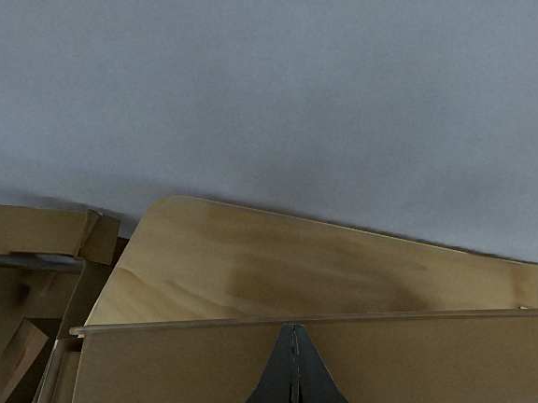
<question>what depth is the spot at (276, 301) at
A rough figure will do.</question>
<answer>17 inches.</answer>
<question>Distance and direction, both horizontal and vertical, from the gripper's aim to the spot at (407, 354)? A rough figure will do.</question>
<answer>2 inches right; 1 inch down.</answer>
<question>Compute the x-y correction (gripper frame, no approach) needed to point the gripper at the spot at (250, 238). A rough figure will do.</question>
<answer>Move the gripper 2 inches left and 6 inches down.</answer>
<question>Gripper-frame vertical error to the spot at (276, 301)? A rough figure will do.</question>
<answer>Go 9 inches down.</answer>
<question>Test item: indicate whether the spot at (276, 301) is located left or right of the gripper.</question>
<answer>Left.</answer>
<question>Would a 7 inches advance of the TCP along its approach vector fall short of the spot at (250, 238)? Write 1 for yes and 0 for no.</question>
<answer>1</answer>
